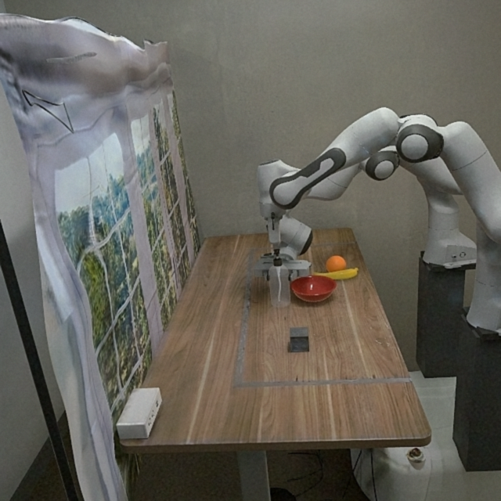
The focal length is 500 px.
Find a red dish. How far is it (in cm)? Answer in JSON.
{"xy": [310, 285], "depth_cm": 186.4}
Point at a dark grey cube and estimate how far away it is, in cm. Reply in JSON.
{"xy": [296, 338], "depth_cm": 148.1}
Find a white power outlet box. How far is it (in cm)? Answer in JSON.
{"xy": [142, 416], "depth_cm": 121.4}
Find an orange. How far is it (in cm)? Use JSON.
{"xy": [337, 262], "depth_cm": 195.1}
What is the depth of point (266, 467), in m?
1.25
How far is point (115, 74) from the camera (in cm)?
127.1
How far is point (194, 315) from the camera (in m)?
1.77
